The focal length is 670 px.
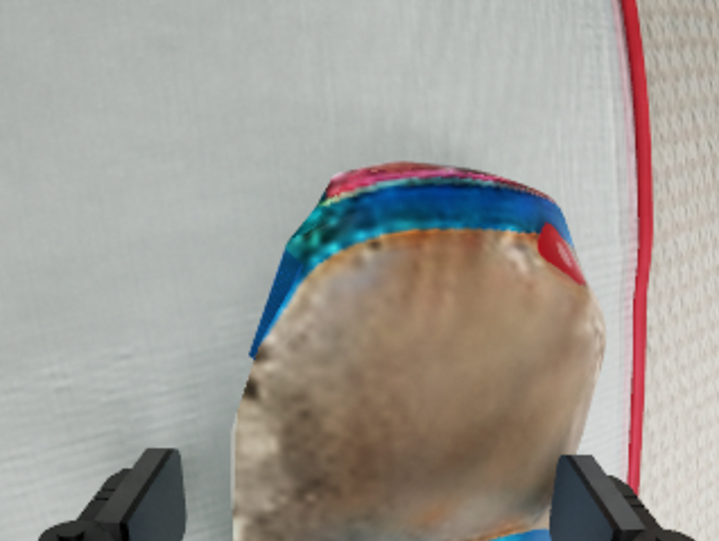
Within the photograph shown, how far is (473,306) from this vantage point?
0.424 feet

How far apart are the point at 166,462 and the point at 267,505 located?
0.023 m

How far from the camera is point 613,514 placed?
0.362 ft

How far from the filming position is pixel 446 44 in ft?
0.574

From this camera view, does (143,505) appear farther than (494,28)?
No

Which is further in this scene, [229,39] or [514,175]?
[514,175]

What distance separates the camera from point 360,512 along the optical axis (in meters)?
0.133

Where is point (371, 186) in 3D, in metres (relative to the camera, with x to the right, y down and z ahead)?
(0.002, -0.016, 0.127)

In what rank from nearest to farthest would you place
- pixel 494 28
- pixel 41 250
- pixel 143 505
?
pixel 143 505
pixel 41 250
pixel 494 28

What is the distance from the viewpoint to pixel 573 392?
0.462ft

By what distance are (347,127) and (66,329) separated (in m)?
0.082

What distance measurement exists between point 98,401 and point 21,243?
4.1cm

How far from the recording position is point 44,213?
13.8 centimetres

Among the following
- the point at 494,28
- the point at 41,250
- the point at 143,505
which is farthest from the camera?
the point at 494,28

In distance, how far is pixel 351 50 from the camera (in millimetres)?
164

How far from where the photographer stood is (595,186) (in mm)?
202

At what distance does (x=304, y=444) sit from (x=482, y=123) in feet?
0.338

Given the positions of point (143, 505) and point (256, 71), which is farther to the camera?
point (256, 71)

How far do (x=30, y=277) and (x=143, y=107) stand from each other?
0.148 ft

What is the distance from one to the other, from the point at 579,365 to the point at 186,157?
0.325ft

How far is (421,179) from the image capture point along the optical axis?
13.1 cm

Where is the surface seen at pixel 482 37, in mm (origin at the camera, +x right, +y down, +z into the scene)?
(34, -66, 180)

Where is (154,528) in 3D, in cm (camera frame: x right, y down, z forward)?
(-4.0, 4.9, 12.0)
